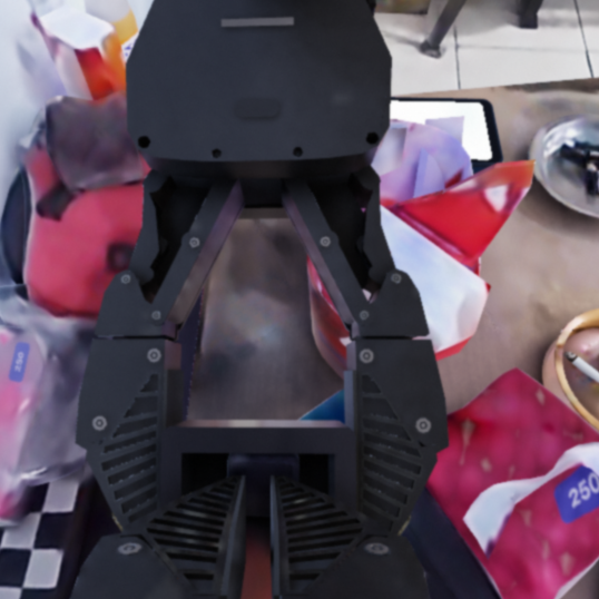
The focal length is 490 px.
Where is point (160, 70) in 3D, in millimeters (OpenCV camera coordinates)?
(-43, -69, 153)

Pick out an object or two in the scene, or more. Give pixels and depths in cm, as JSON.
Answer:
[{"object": "metal ashtray", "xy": [588, 131], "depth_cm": 45.3}]

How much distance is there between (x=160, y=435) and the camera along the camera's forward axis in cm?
14.9

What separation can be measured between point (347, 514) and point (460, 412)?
6.89 inches

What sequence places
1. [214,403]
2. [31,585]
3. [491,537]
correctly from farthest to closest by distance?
[31,585], [214,403], [491,537]

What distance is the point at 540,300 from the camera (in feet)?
1.243

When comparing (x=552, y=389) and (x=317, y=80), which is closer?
(x=317, y=80)

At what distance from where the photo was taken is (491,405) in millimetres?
271

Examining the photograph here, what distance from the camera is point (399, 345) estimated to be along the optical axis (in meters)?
0.156

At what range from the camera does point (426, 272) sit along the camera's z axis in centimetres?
25.4

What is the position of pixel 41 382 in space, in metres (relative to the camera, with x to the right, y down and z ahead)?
(-0.276, 0.089, 0.498)

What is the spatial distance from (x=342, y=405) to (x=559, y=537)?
4.94 inches

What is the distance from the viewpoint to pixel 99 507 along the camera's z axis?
0.525 m

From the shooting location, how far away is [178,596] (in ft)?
0.257

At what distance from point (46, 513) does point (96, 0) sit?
660 millimetres

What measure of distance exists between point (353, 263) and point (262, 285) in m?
0.211

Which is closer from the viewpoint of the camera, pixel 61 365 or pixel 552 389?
pixel 552 389

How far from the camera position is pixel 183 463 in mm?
145
